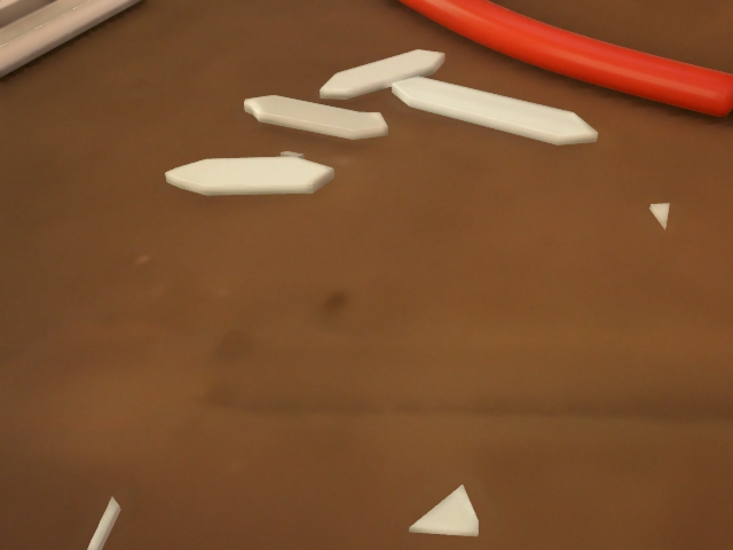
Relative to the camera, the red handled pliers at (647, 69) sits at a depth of 8 inches.
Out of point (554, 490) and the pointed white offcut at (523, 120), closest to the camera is point (554, 490).
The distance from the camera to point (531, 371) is 6 inches.
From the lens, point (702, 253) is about 6 inches away.
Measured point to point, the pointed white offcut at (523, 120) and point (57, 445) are 5 inches apart.
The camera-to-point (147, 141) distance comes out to 8 inches.
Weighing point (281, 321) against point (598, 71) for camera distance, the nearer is point (281, 321).
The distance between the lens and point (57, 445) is 5 inches.
